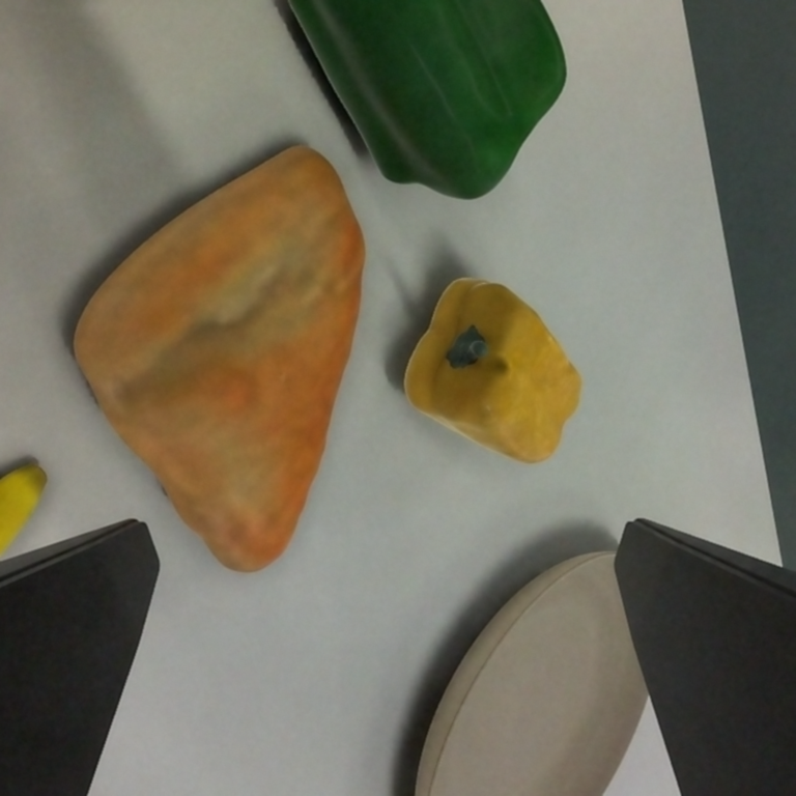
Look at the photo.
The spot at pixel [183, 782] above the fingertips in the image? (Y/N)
N.
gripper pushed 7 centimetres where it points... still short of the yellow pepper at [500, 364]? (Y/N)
Y
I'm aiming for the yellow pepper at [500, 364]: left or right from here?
That's right.
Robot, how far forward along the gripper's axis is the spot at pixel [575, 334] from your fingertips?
About 25.5 centimetres along the axis.
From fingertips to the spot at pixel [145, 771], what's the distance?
About 23.2 centimetres from the spot at pixel [145, 771].
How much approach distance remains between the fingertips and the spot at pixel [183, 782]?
Around 5.0 centimetres forward.
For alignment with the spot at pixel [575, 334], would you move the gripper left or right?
Right, as far as I can tell.
